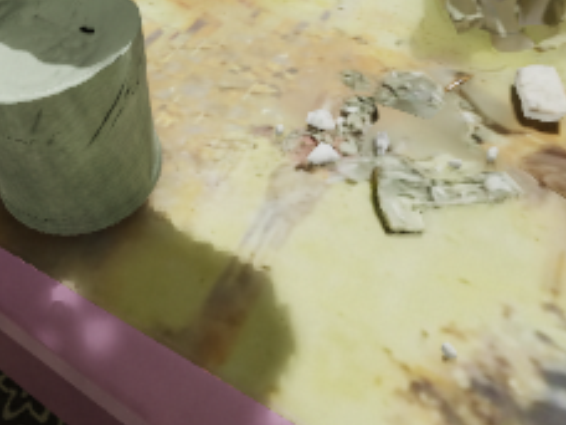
line length the pale green cylindrical container @ x=6, y=78 to the surface at x=388, y=98:
187 mm
closest to lens, the surface at x=549, y=157 or the surface at x=85, y=160:
The surface at x=85, y=160
the surface at x=93, y=65 ↔ the surface at x=70, y=33 distance:
30 mm
the pale green cylindrical container @ x=6, y=78 depth (from camera):
190 mm
